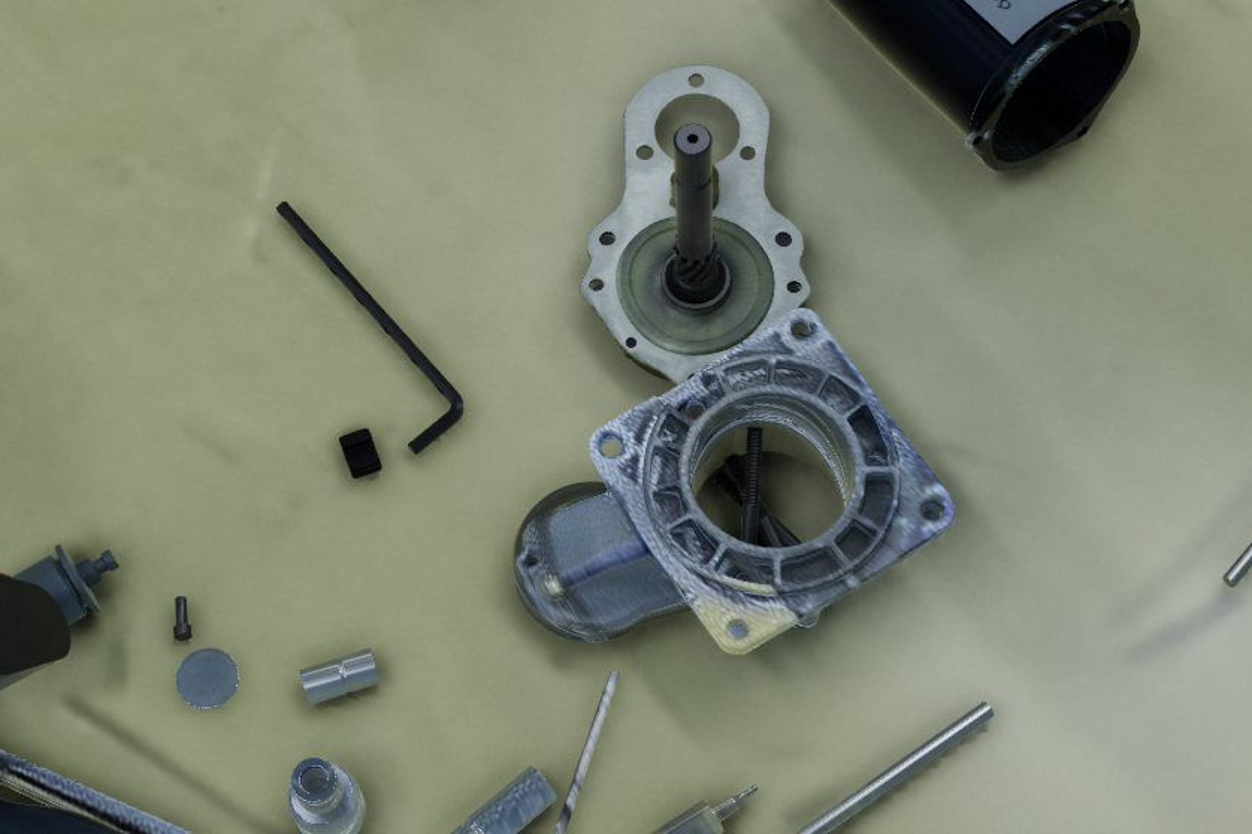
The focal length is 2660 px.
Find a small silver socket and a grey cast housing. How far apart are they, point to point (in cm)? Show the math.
Small silver socket: at (323, 686), depth ~ 86.0 cm
Grey cast housing: at (616, 553), depth ~ 84.5 cm
Gap across the image ~ 10.5 cm
Depth gap = 86.0 - 84.5 = 1.5 cm
Straight-line distance = sqrt(gap across the image**2 + depth gap**2) = sqrt(10.5**2 + 1.5**2) = 10.6 cm
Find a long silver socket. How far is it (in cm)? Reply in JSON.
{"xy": [532, 789], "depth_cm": 84.2}
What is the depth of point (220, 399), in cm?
91.6
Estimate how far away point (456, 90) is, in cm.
96.7
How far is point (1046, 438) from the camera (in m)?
0.91
